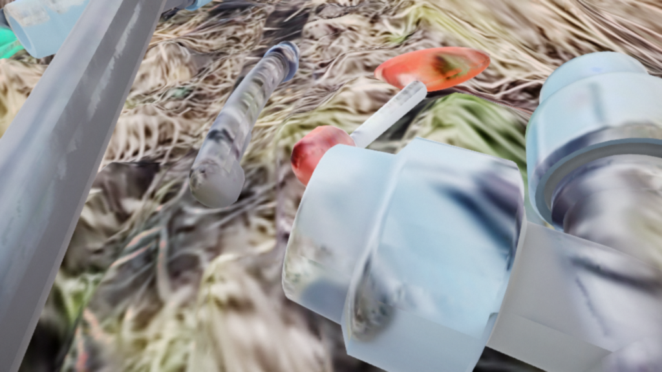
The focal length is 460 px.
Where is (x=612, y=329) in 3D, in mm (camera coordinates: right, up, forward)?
(66, -34, 106)

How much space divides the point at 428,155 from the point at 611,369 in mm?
65

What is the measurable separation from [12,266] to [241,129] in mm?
108

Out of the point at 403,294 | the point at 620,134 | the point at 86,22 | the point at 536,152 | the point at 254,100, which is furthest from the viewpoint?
the point at 254,100

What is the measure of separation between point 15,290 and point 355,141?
0.12 metres

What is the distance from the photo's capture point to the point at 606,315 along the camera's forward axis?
0.351ft

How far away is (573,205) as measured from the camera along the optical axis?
0.14m

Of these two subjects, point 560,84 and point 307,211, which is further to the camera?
point 560,84

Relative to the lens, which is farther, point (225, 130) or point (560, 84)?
point (225, 130)

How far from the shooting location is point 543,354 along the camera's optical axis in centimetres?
11.4

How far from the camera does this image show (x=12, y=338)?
0.12m

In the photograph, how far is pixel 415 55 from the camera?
0.25 m

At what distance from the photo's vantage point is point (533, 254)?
0.12 m

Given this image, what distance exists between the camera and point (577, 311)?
109mm

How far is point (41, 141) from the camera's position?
0.505 ft

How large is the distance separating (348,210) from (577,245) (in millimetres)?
60

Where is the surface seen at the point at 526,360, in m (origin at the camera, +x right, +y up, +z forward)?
(0.052, -0.046, 0.121)
